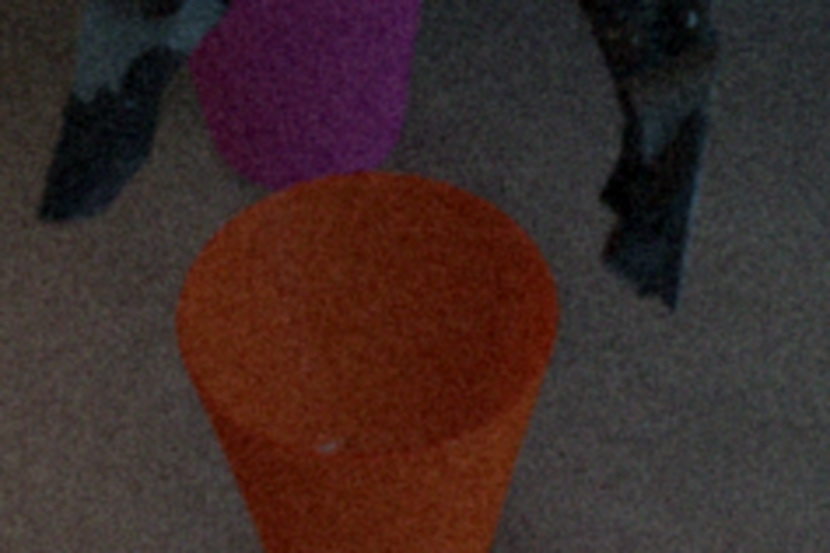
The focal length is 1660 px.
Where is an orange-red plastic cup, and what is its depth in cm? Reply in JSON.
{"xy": [344, 292], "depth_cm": 39.0}
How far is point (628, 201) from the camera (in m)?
0.293
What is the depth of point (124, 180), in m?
0.349
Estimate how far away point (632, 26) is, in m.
0.293
